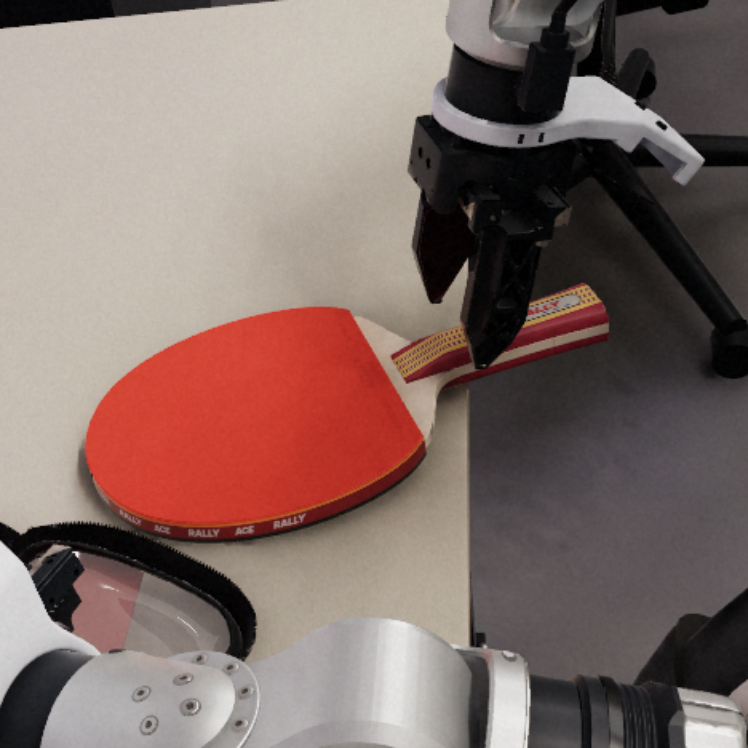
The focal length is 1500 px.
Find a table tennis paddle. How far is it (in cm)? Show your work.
Location: (213, 467)
Edge pixels: (89, 469), (607, 340)
Span in pixels = √((607 − 89)² + (469 − 340)²) = 534 px
True span ≈ 25.3 cm
Depth = focal length × true span / span in pixels = 1500 × 25.3 / 534 = 71.1 cm
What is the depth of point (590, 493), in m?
1.74
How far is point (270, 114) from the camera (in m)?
0.94
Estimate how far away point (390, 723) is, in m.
0.37
